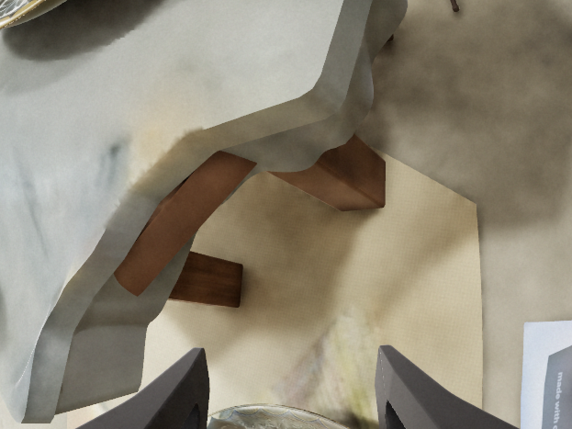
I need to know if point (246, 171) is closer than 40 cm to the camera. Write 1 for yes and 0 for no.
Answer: 1
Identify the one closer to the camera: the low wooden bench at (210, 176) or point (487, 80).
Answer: the low wooden bench at (210, 176)
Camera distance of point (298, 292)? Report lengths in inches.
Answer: 16 in
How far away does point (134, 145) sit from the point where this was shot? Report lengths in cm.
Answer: 20 cm
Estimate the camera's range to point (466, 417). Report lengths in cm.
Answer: 7 cm
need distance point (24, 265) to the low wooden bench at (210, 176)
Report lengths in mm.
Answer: 135 mm
